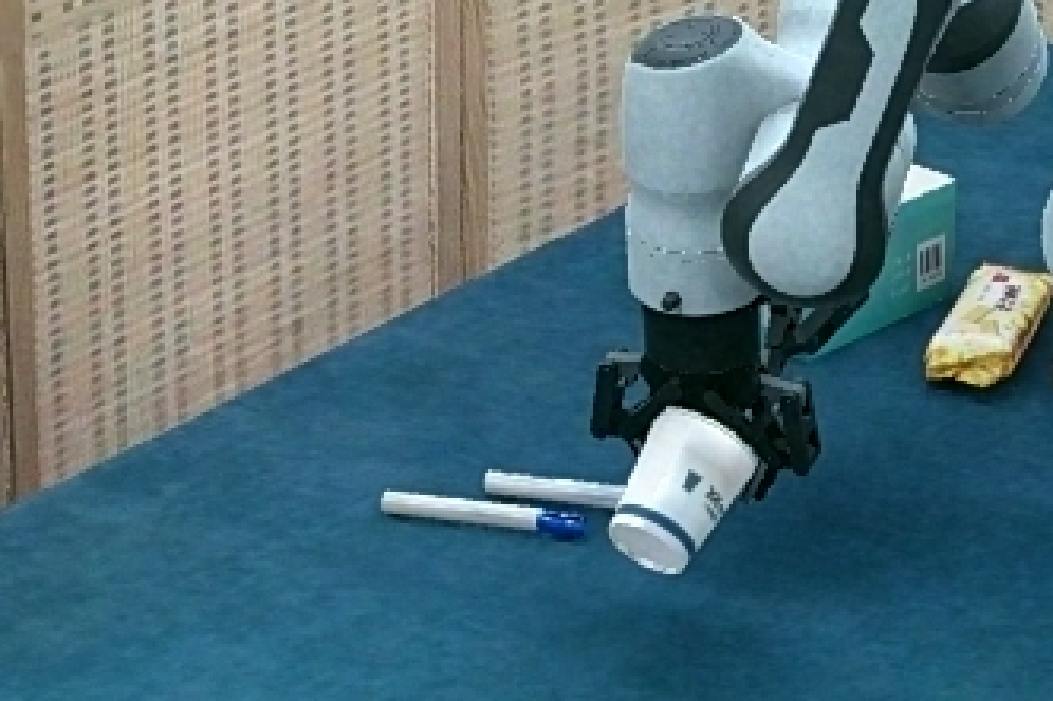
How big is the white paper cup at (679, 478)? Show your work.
True span ≈ 10.5 cm
Opposite edges: (624, 554), (719, 425)
Span in pixels = √((719 - 624)² + (554 - 425)²) = 160 px
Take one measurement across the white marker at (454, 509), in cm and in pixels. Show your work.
True span ≈ 10.7 cm
Opposite edges: (381, 501), (535, 519)
Span in pixels = √((535 - 381)² + (519 - 501)²) = 155 px
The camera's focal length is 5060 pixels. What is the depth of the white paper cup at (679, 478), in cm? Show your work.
Depth = focal length · true span / span in pixels = 5060 · 10.5 / 160 = 332.1 cm
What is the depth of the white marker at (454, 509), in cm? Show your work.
Depth = focal length · true span / span in pixels = 5060 · 10.7 / 155 = 349.3 cm
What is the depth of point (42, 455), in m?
3.972
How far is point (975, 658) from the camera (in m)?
3.228
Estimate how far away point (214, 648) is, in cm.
323.8
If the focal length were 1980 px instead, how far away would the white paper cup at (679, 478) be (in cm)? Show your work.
Depth = focal length · true span / span in pixels = 1980 · 10.5 / 160 = 129.9 cm
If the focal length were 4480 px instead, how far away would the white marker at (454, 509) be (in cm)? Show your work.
Depth = focal length · true span / span in pixels = 4480 · 10.7 / 155 = 309.3 cm
